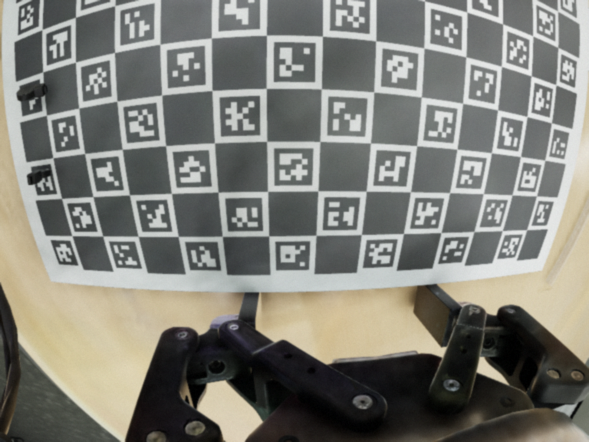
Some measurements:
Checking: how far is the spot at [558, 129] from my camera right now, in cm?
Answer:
11.1 centimetres.
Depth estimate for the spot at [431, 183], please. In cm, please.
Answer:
12.1 centimetres.
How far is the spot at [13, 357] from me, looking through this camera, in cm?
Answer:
7.6 centimetres.
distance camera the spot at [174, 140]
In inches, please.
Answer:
4.3 inches.
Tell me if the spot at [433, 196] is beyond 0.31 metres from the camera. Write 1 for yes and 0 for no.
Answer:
0
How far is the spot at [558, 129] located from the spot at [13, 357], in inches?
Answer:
10.7 inches.
